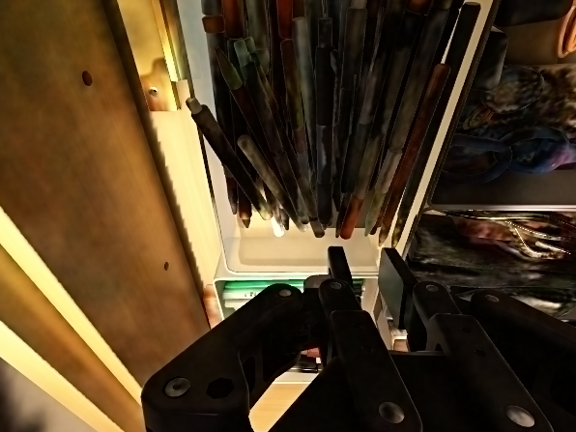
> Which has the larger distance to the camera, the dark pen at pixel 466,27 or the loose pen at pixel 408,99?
the loose pen
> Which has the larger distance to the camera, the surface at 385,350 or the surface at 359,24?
the surface at 359,24
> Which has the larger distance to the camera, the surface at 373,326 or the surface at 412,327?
the surface at 412,327
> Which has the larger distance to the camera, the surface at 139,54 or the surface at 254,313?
the surface at 139,54
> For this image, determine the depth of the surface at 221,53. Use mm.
approximately 169 millimeters
